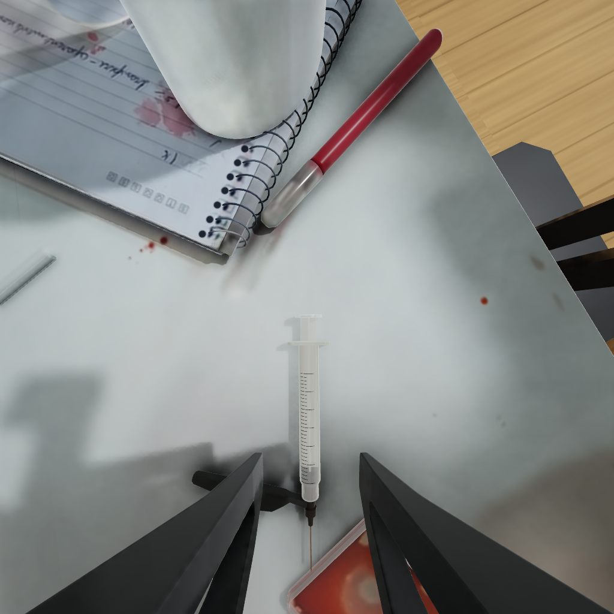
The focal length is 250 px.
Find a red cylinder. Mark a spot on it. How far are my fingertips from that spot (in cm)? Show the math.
Where the fingertips would meet: pixel (311, 469), depth ≈ 9.1 cm
Red cylinder: pixel (382, 96), depth ≈ 13.1 cm
Forward = object depth - fingertip depth = 13.1 - 9.1 = 4.0 cm
Right of the fingertips ≈ 3.9 cm
Down from the fingertips ≈ -17.3 cm
Distance = sqrt(forward^2 + right^2 + down^2) = sqrt(4.0^2 + 3.9^2 + (-17.3)^2) = 18.2 cm
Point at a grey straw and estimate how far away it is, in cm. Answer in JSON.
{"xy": [6, 292], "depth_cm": 13.1}
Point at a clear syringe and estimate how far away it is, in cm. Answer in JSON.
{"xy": [309, 354], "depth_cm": 12.2}
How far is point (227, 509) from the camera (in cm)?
5.4
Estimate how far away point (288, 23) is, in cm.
8.7
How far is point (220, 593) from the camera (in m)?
0.06
